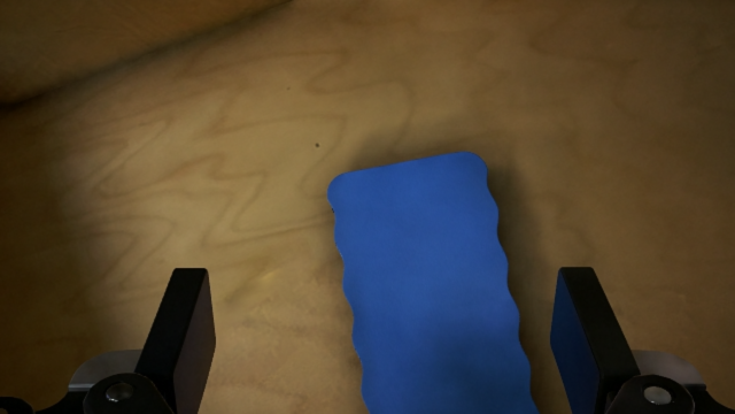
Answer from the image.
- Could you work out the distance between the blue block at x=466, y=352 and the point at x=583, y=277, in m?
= 0.09
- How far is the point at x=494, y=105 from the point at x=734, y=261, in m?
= 0.10
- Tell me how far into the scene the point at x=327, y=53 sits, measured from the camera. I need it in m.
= 0.30
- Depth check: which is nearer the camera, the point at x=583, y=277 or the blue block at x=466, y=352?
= point at x=583, y=277
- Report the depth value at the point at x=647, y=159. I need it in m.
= 0.28
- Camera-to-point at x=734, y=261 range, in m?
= 0.28
